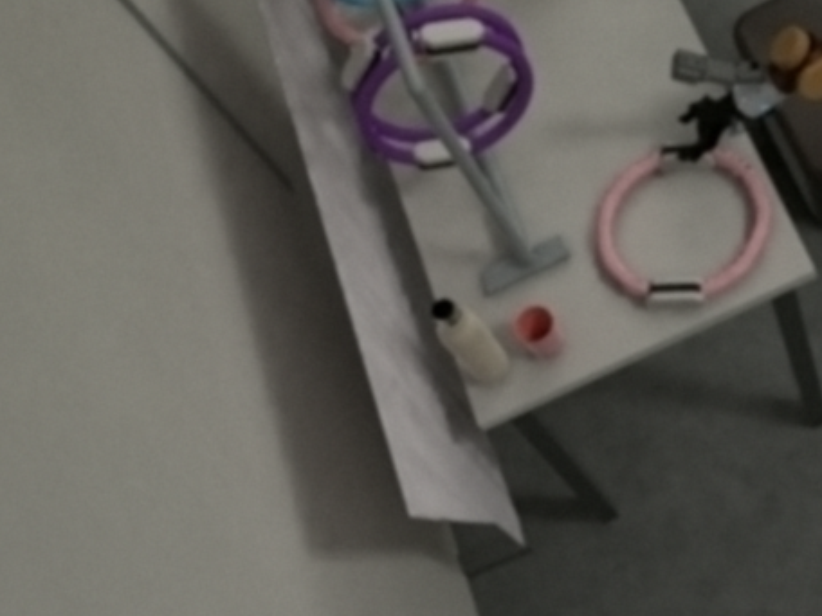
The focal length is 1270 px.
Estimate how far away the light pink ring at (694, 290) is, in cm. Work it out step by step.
Physical span: about 28.0 cm
Opposite edges: (622, 285), (745, 162)
Span in the image = sqrt((745 - 622)^2 + (285 - 162)^2) = 174 px
Depth = focal length * physical span / span in the image = 1270 * 28.0 / 174 = 204.4 cm
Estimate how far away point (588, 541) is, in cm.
269.4
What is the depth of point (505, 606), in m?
2.70
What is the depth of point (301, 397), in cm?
218.4
